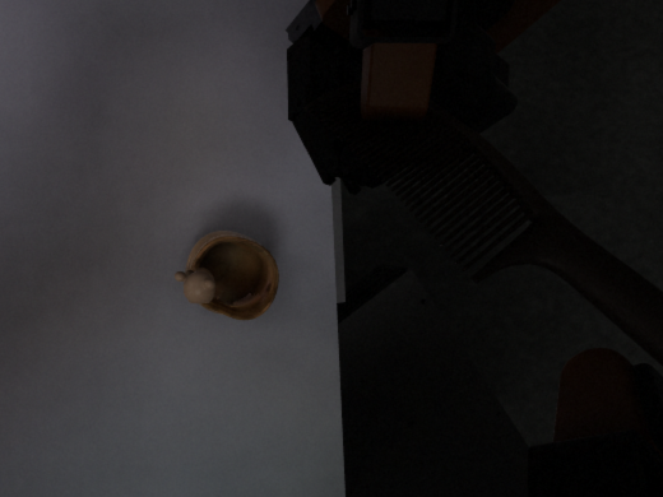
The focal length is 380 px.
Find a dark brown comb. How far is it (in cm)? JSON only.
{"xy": [599, 280], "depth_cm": 11.3}
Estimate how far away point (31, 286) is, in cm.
36.4
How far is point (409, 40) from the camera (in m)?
0.138
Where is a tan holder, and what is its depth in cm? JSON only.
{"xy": [247, 273], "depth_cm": 39.3}
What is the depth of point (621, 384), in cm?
8.2
